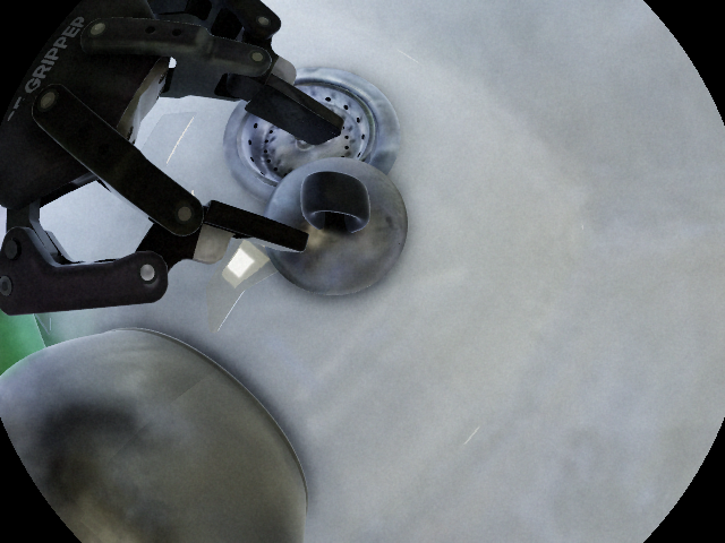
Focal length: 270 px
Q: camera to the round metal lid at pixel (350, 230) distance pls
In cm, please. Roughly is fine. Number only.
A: 12
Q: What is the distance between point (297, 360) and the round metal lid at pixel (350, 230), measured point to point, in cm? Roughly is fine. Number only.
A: 7
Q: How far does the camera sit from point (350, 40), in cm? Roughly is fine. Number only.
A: 15
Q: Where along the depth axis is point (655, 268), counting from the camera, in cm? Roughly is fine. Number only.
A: 10
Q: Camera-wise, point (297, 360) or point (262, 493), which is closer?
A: point (262, 493)
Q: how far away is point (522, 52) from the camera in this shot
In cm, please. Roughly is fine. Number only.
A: 11
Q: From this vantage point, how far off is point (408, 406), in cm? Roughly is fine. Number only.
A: 14
